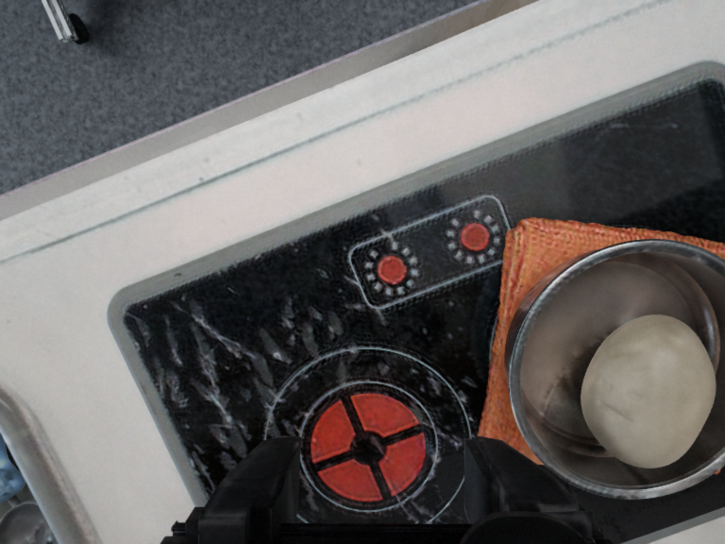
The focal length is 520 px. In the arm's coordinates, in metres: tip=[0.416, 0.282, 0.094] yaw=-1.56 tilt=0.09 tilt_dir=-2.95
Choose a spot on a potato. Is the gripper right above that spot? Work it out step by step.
Potato: at (665, 394)
Spot straight below the gripper: (374, 394)
Error right in the image ≈ 0.101 m
Error up in the image ≈ 0.015 m
Image right, in the arm's axes = (cos(yaw), sin(yaw)) = (cos(-1.56), sin(-1.56)) = (0.011, -1.000)
Image up, in the arm's axes = (-sin(yaw), cos(yaw)) = (1.000, 0.011)
Move = error right * image right + error up * image up = 0.101 * (0.011, -1.000) + 0.015 * (1.000, 0.011) = (0.016, -0.101) m
New position = tip + move = (0.416, 0.282) + (0.016, -0.101) = (0.432, 0.181) m
Length of the move = sqrt(0.016^2 + (-0.101)^2) = 0.102 m
Lined up (within 0.02 m)? 0.102 >= 0.02, so no
